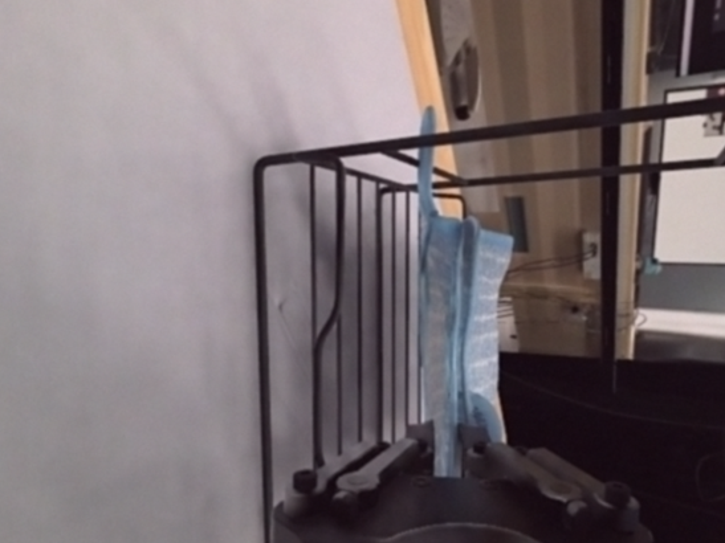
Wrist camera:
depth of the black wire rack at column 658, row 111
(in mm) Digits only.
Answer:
131
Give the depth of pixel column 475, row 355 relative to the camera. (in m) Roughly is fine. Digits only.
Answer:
0.25
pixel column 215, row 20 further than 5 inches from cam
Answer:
Yes.
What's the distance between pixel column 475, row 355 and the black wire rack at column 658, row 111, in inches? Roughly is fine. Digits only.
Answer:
6
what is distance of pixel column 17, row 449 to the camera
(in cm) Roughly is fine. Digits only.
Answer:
14
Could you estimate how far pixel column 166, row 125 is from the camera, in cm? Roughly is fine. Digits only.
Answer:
18
